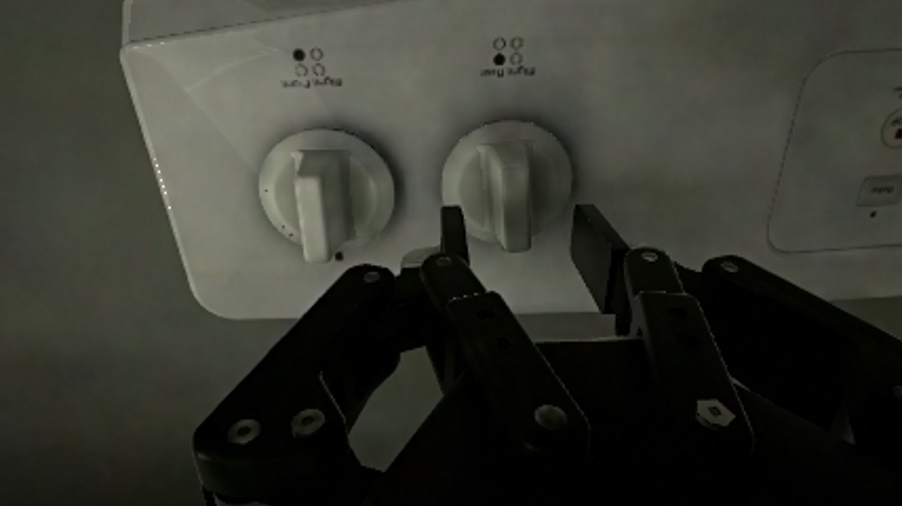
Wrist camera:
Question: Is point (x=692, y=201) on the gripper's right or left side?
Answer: It's right for point (x=692, y=201).

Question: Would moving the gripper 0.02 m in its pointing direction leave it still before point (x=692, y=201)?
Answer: yes

